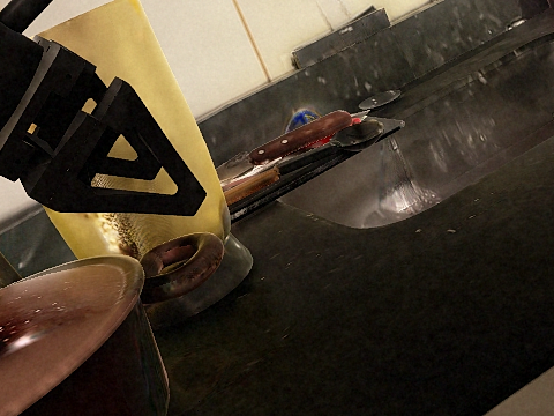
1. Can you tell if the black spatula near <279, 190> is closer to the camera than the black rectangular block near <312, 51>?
Yes.
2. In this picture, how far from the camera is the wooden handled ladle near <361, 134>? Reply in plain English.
I'd estimate 760 mm.
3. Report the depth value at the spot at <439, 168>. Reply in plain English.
About 846 mm.
